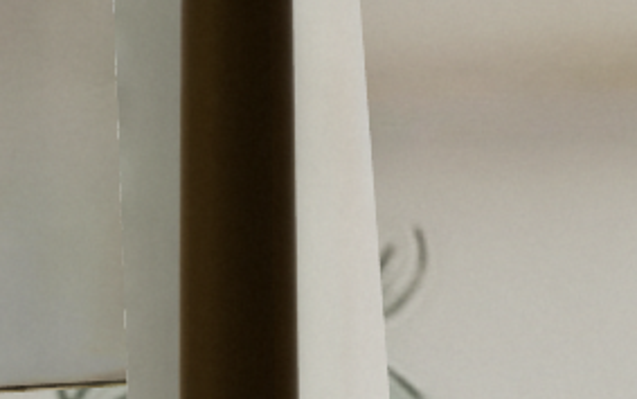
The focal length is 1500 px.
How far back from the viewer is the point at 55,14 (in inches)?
11.51

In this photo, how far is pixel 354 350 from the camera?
30.3 cm

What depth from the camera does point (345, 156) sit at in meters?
0.32

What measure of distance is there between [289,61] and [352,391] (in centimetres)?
20.1

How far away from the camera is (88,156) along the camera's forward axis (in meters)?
0.29

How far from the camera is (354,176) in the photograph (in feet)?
1.12

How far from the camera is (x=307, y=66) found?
25.9 cm

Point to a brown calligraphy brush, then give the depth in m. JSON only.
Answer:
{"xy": [223, 167], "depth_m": 0.092}

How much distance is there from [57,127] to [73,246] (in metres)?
0.02

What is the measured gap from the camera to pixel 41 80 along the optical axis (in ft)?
0.95

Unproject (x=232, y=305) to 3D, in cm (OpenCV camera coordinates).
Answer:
(-0.5, 0.6, 9.1)

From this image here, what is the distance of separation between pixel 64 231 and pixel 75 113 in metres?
0.02

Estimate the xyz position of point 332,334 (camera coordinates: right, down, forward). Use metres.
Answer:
(0.002, 0.023, 0.262)

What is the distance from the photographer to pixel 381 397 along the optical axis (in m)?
0.36
